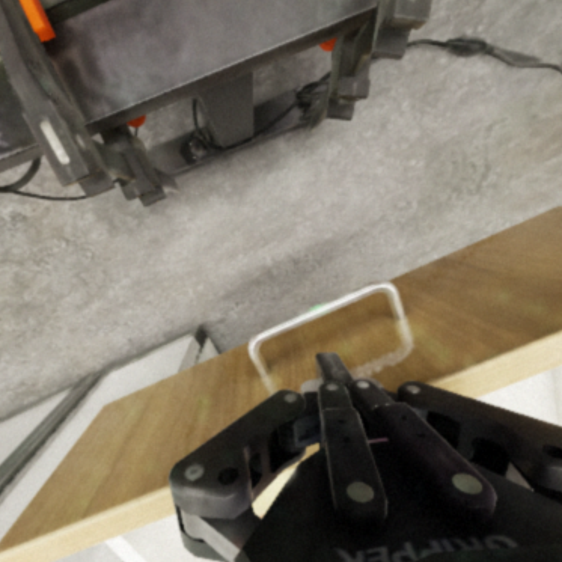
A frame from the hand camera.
Taking pixel <252, 522> as the closer one, how much farther is pixel <472, 407>? Tell me briefly. 3.4 centimeters, approximately.
What depth would a depth sensor at the camera report for pixel <478, 421>? Tell me briefly. Pixel <478, 421> sits about 10.0 centimeters away.
Answer this for the image: pixel <404, 386> closer to the camera than pixel <359, 550>? no
I want the one farther from the camera, pixel <270, 406> or pixel <217, 213>. Tell me briefly. Pixel <217, 213> is the more distant one.
